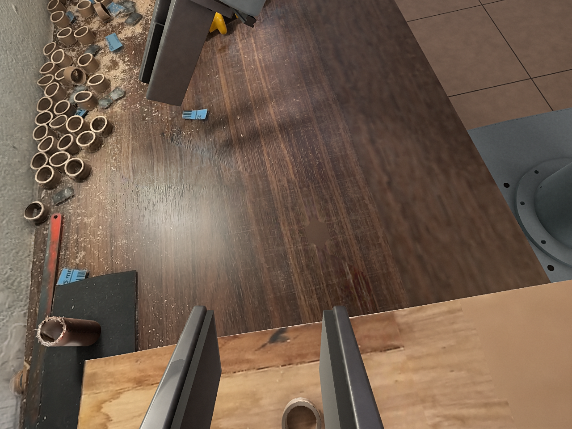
[request] The brown ring at pixel (91,62) and the blue scrap at pixel (72,277): which of them is farther from the lens?
Options: the brown ring | the blue scrap
[reply] the brown ring
[request] Between point (218,38) and point (313,258), what's closest to the camera?
Options: point (313,258) | point (218,38)
[reply] point (313,258)
[request] How far apart are the hacksaw blade at pixel (48,266) and the blue scrap at pixel (72,277) in real space, point to point?
Options: 0.013 m | 0.029 m
[reply] 0.029 m
[request] How much distance separates the camera from the hacksaw blade at pixel (48,266)?
Options: 0.160 m | 0.573 m | 0.084 m | 0.302 m
[reply] 0.302 m
[request] Distance of point (107,89) from the lens?
Options: 0.384 m | 0.191 m
[reply] 0.384 m
[request] How distant is point (46,52) from the brown ring at pixel (91,62)?
Options: 0.079 m | 0.037 m
[reply] 0.079 m
